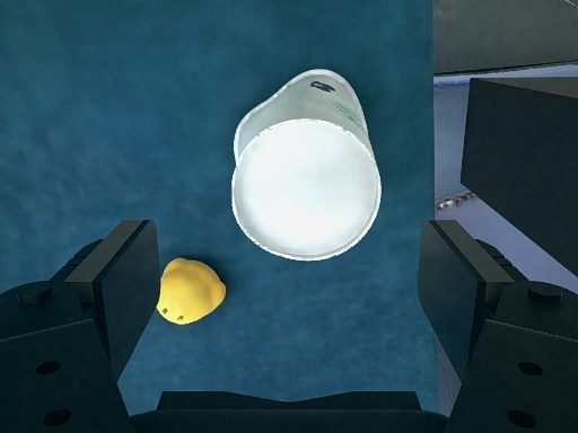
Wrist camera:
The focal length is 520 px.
Does the small yellow duck at 186,302 lie farther from the camera than the surface at 24,312? Return a boolean.
True
What distance separates the surface at 318,405 from the white paper cup at 317,127? Round it.
13 cm.
Which is closest to the camera between the white paper cup at 317,127 and the surface at 456,301?
The surface at 456,301.
